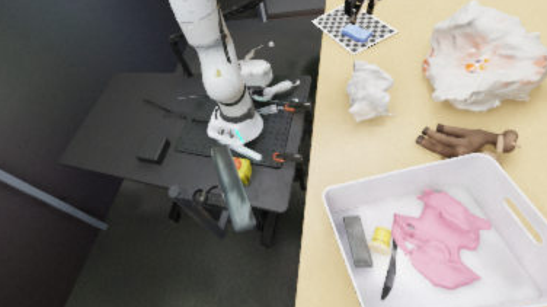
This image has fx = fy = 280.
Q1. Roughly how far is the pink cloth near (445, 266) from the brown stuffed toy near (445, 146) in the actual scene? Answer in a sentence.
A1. I get 0.329 m.

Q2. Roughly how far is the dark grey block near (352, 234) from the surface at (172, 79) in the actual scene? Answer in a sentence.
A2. I get 1.075 m.

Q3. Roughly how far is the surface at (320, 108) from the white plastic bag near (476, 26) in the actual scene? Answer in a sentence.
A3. I get 0.510 m.

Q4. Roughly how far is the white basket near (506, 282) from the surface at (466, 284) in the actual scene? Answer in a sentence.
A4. I get 0.080 m.

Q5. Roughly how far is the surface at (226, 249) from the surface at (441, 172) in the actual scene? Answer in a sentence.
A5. I get 1.407 m.

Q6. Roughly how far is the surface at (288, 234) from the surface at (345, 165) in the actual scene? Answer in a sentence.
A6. I get 1.030 m.

